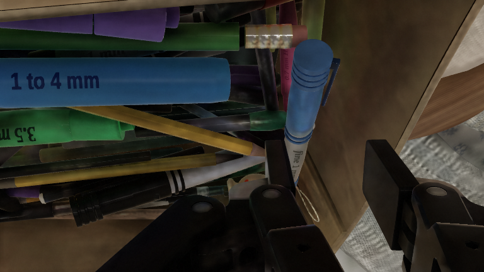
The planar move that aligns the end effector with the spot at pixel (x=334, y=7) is 15 mm to the right and 47 mm up.
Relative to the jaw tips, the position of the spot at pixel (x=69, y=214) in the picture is lower.
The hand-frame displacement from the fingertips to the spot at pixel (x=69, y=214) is 131 mm to the left, 72 mm down and 84 mm forward.
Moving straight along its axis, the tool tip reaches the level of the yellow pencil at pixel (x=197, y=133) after 54 mm.
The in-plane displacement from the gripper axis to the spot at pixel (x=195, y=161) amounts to 55 mm to the left and 35 mm down.
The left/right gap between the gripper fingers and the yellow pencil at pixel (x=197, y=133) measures 51 mm to the left.
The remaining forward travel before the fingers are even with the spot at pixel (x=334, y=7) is 77 mm.
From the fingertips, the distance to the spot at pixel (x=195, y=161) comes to 101 mm.
